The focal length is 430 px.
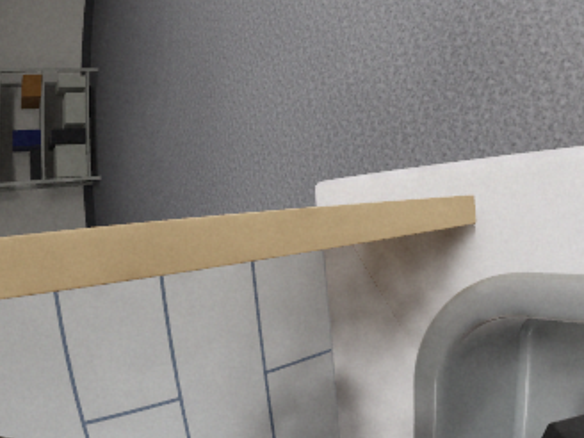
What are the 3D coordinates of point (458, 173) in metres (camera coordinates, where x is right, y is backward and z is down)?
(0.053, -0.130, -0.015)

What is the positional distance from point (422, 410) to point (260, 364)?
66mm

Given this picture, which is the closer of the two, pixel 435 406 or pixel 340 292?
pixel 435 406

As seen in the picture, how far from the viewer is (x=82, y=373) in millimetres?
125

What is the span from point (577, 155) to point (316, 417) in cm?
15.1

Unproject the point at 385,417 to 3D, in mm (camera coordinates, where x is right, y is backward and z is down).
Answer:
(38, -163, 83)

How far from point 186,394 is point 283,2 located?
1.319 meters

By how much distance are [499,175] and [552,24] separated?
2.364 feet

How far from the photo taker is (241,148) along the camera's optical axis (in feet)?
4.921

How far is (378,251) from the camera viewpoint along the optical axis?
161mm

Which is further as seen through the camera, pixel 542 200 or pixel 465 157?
pixel 465 157

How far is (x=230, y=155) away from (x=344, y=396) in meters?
1.440

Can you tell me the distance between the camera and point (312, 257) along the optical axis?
0.601ft

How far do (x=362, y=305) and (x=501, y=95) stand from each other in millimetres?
715

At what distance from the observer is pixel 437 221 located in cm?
11.3

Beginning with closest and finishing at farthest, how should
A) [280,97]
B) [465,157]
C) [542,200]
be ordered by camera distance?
1. [542,200]
2. [465,157]
3. [280,97]

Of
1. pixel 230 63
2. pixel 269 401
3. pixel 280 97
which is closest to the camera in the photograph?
pixel 269 401

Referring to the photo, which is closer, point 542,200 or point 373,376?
point 542,200

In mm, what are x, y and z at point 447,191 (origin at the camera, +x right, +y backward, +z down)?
(51, -134, -9)

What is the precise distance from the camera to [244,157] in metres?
1.485

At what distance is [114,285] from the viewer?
0.134m

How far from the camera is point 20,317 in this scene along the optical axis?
114 millimetres

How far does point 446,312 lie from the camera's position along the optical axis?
132mm
